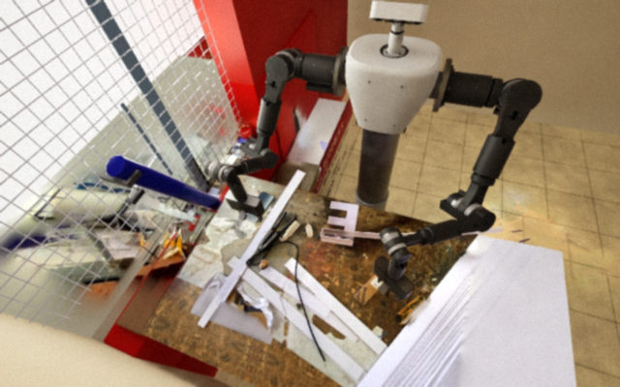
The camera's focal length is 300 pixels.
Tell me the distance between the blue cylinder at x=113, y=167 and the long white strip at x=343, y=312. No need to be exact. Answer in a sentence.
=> My estimate is 37 in.
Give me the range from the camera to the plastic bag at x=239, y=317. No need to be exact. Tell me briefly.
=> Depth: 45 in.
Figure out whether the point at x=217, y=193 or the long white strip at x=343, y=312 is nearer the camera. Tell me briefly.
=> The long white strip at x=343, y=312, it seems.
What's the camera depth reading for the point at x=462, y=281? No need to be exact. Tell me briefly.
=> 47 in.
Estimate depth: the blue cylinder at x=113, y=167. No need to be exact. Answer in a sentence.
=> I'd estimate 38 in.
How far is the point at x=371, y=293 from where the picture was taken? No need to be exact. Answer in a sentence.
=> Its depth is about 47 in.
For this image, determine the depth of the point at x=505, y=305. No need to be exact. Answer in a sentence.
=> I'd say 43 in.
